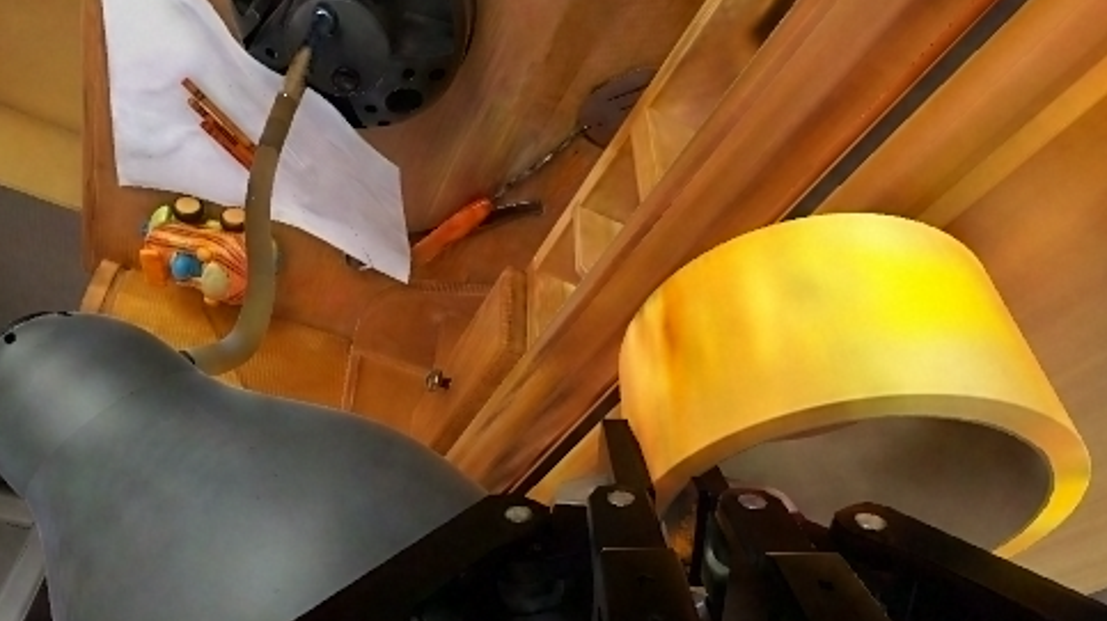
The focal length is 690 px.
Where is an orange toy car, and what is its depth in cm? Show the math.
Pixel: (182, 234)
Endpoints: (193, 197), (193, 285)
Size in pixels = 285 − 197 = 88 px
Real size ≈ 8.6 cm
Depth = focal length × real size ÷ size in pixels = 690 × 8.6 ÷ 88 = 67.4 cm
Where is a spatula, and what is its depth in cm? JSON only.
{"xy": [599, 122], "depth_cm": 58.0}
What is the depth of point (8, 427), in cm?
18.2
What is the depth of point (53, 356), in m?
0.187
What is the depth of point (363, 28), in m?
0.449
